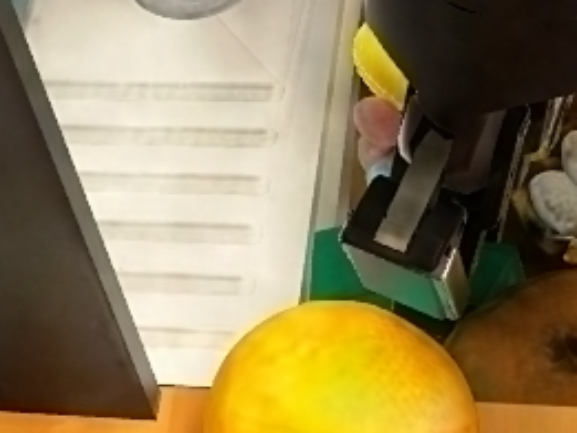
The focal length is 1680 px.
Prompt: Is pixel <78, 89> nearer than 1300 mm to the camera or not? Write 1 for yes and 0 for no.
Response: 1

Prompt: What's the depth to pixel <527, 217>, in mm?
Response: 566 mm.

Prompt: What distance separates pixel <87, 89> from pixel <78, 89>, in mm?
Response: Looks like 3 mm.

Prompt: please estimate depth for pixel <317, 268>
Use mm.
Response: I'd say 577 mm.

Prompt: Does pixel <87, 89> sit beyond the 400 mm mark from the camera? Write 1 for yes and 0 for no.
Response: 1

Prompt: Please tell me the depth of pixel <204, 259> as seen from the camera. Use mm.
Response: Roughly 484 mm.

